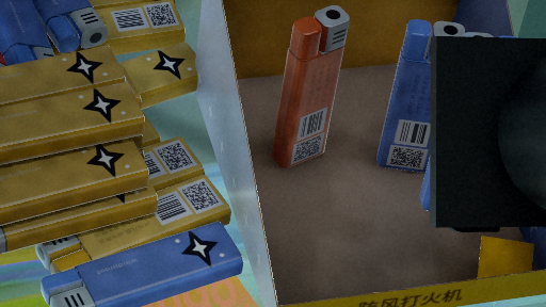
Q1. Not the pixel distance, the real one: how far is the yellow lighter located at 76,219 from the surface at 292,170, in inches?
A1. 4.4

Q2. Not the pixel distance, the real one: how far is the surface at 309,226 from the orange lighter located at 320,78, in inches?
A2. 2.6

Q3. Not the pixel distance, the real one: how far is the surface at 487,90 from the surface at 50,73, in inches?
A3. 9.1

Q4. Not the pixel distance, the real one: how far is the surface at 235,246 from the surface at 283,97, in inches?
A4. 2.8

